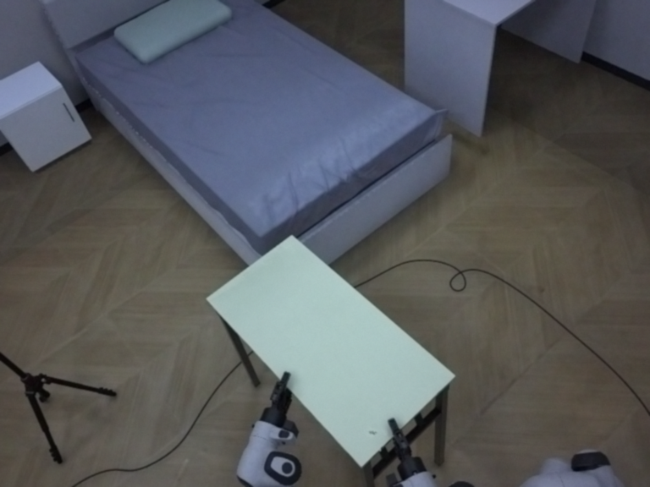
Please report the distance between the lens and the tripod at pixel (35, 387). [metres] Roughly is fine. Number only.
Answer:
2.3
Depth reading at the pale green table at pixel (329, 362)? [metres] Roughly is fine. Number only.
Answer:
1.9
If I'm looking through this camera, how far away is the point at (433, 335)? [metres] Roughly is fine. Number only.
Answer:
2.7
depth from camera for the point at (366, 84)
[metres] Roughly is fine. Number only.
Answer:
3.1
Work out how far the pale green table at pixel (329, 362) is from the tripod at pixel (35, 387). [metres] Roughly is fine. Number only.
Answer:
1.3
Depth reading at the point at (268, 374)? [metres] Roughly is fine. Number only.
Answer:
2.7
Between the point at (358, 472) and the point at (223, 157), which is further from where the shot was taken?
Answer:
point at (223, 157)
